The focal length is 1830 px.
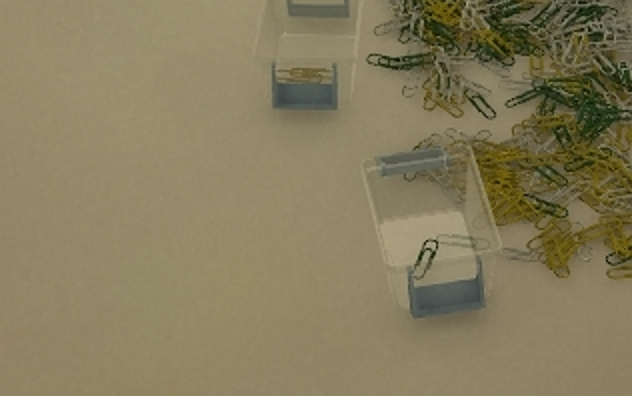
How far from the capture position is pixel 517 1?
3.676ft

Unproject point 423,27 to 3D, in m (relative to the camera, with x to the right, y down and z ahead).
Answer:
(0.064, -0.103, 1.108)

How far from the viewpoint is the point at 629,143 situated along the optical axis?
3.380ft

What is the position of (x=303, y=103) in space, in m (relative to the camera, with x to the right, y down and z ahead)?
(-0.007, -0.055, 1.054)

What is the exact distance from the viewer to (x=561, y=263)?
3.181ft

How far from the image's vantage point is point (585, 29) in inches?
43.17

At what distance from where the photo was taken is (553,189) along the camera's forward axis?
100.8cm

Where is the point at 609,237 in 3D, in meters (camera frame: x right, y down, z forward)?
(0.153, 0.020, 0.980)

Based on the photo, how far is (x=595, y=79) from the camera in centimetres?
107.1

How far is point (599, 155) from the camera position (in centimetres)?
102.2

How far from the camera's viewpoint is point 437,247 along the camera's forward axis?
975 mm

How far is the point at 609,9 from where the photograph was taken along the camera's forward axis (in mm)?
1115
